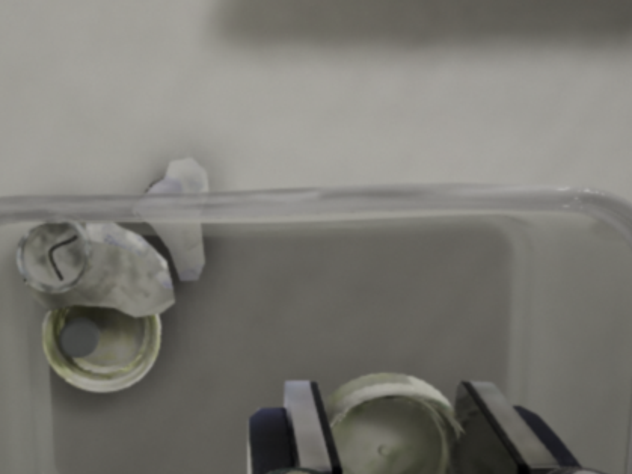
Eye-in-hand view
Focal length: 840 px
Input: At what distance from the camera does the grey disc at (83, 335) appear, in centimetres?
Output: Close to 22.1 cm.
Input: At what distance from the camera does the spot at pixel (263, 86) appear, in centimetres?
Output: Close to 22.5 cm.
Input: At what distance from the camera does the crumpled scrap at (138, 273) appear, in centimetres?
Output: Close to 21.9 cm.
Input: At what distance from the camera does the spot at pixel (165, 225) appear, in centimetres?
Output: Close to 22.3 cm.
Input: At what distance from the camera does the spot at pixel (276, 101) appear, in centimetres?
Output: Close to 22.6 cm.
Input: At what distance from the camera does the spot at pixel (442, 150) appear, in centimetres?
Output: Close to 23.4 cm.
